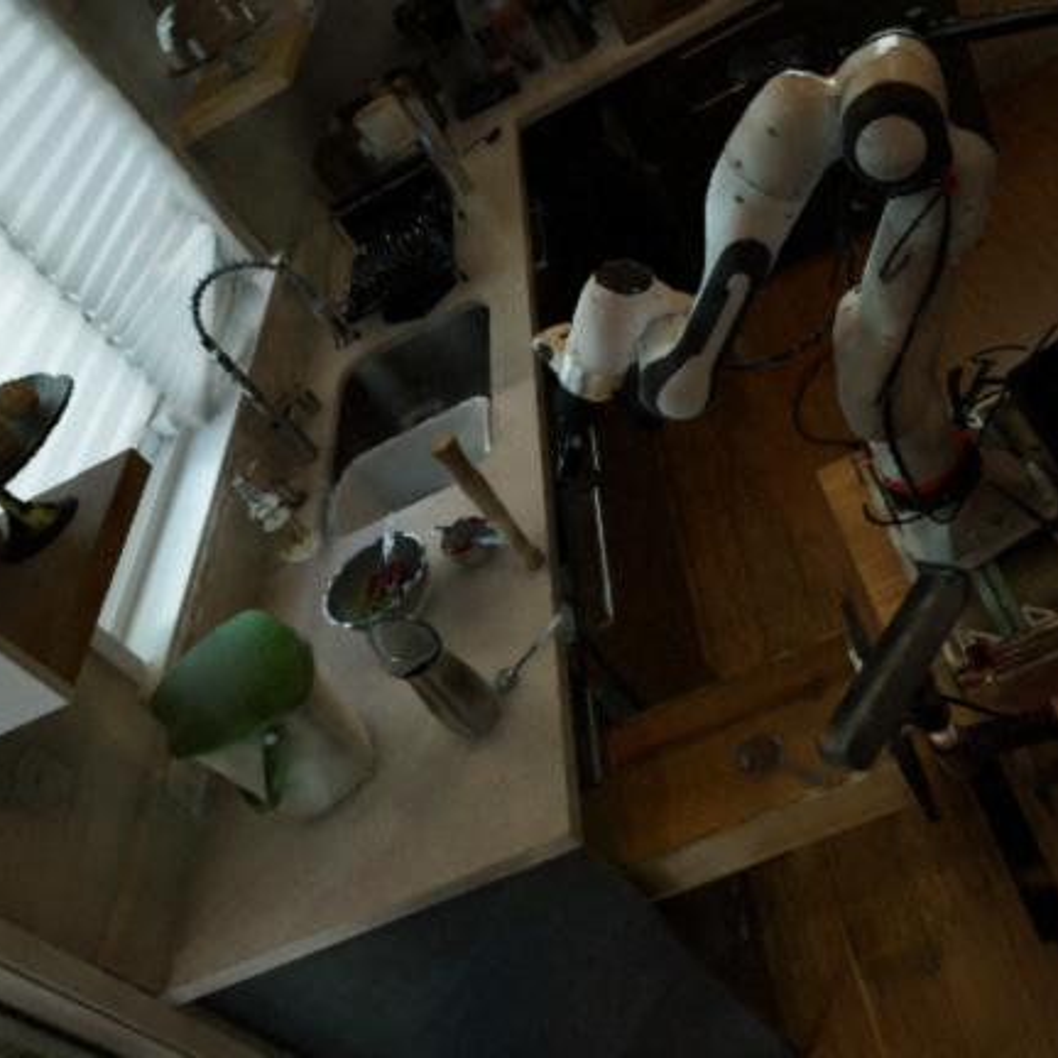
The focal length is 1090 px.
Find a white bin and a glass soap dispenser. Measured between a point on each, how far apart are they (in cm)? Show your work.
White bin: at (270, 704), depth ≈ 143.6 cm
Glass soap dispenser: at (297, 547), depth ≈ 206.2 cm
Gap in the image plane ≈ 26.3 cm
Depth gap = 206.2 - 143.6 = 62.6 cm
Total distance = sqrt(gap in the image plane^2 + depth gap^2) = sqrt(26.3^2 + 62.6^2) = 67.9 cm
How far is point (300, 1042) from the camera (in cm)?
166.3
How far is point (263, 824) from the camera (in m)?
1.63
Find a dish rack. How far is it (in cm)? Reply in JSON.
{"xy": [375, 216], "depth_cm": 283.1}
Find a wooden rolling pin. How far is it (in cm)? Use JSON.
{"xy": [454, 456], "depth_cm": 158.8}
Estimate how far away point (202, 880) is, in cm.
160.6
